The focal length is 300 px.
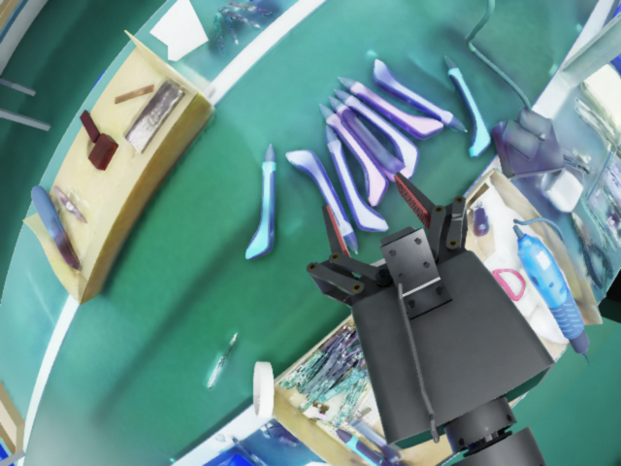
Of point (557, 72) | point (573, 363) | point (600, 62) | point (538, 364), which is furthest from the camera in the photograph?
point (573, 363)

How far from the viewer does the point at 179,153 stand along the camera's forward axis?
0.455 m

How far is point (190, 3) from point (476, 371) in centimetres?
73.3

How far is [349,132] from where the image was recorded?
41.1 centimetres

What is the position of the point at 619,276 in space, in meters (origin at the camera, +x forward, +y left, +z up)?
(0.548, -0.920, -0.129)

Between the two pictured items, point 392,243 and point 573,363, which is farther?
point 573,363

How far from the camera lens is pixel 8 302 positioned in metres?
0.591

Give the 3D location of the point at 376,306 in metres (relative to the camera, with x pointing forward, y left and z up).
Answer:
(0.179, -0.041, -0.045)

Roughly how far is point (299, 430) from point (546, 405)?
1.397m

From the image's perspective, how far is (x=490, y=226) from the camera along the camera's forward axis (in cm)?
38.0

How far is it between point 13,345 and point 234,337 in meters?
0.900

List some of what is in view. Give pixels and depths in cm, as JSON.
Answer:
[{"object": "white paper", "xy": [188, 33], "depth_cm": 46.5}, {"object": "purple pen", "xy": [378, 153], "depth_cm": 40.2}, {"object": "cardboard tray", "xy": [107, 200], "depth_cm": 49.2}, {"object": "dark power adapter", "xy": [514, 138], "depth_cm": 33.8}]

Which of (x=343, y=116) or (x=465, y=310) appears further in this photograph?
(x=343, y=116)

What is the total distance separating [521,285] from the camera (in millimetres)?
365

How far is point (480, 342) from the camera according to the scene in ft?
0.433

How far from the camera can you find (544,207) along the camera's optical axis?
36.7 cm

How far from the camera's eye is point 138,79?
48.5 cm

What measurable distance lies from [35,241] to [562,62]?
124.5 cm
